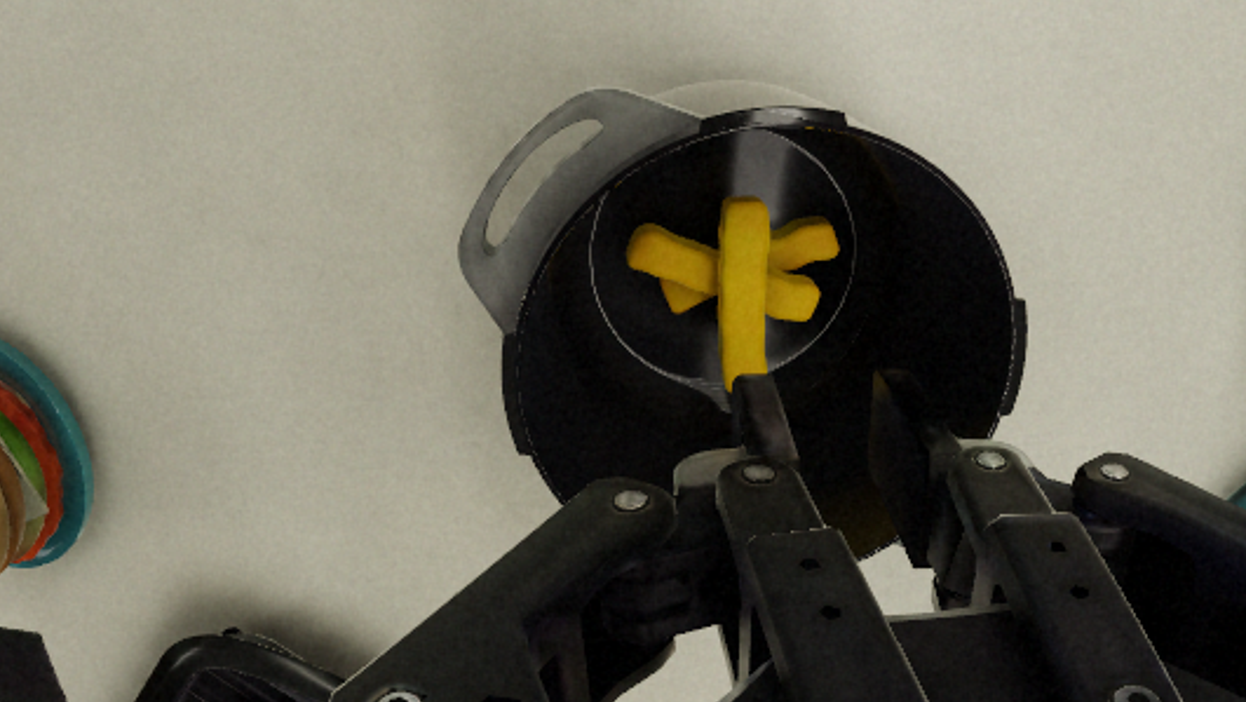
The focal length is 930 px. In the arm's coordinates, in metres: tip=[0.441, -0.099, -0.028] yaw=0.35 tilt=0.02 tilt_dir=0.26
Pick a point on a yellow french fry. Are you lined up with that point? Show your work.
Yellow french fry: at (737, 308)
Spot straight below the gripper: (762, 303)
Offset right in the picture ≈ -0.007 m
Offset up in the picture ≈ -0.002 m
Picture right, in the arm's axes = (cos(yaw), sin(yaw)) = (cos(0.35), sin(0.35)) = (0.939, 0.343)
Picture up, in the arm's axes = (-sin(yaw), cos(yaw)) = (-0.343, 0.939)
Move = offset right × picture right + offset up × picture up = -0.007 × (0.939, 0.343) + (-0.002) × (-0.343, 0.939) = (-0.006, -0.004) m
Target = tip + move = (0.441, -0.099) + (-0.006, -0.004) = (0.435, -0.103) m
Distance to move = √((-0.006)² + (-0.004)²) = 0.007 m
Lined up (within 0.02 m)? 0.007 < 0.02, so yes
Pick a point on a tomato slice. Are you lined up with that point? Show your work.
Tomato slice: at (55, 470)
Spot straight below the gripper: (762, 303)
Offset right in the picture ≈ -0.237 m
Offset up in the picture ≈ -0.057 m
Picture right, in the arm's axes = (cos(yaw), sin(yaw)) = (cos(0.35), sin(0.35)) = (0.939, 0.343)
Picture up, in the arm's axes = (-sin(yaw), cos(yaw)) = (-0.343, 0.939)
Move = offset right × picture right + offset up × picture up = -0.237 × (0.939, 0.343) + (-0.057) × (-0.343, 0.939) = (-0.203, -0.135) m
Target = tip + move = (0.441, -0.099) + (-0.203, -0.135) = (0.238, -0.234) m
Distance to move = √((-0.203)² + (-0.135)²) = 0.244 m
Lined up (within 0.02 m)? 0.244 ≥ 0.02, so no
